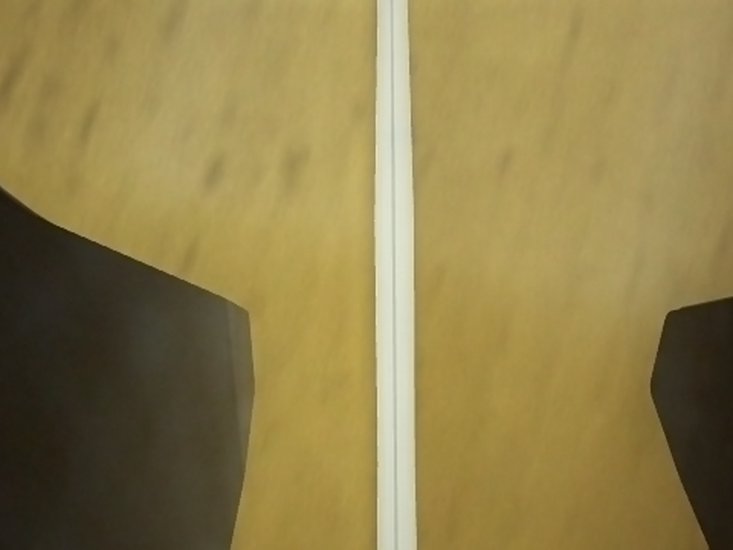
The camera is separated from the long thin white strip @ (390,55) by 163 mm.
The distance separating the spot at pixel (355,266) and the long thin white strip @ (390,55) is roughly 35 mm.
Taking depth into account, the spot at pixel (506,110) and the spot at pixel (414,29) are 21 mm apart.
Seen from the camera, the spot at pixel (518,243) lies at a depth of 168 mm.
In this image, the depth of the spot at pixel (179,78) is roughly 169 mm.
